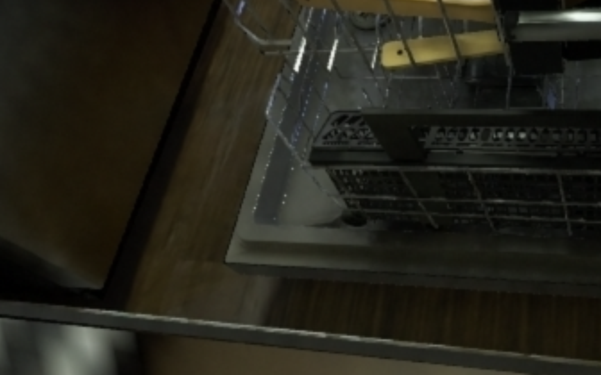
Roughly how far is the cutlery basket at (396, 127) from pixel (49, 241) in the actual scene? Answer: roughly 649 millimetres
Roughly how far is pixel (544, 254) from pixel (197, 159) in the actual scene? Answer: roughly 754 millimetres
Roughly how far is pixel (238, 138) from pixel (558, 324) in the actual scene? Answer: roughly 693 millimetres
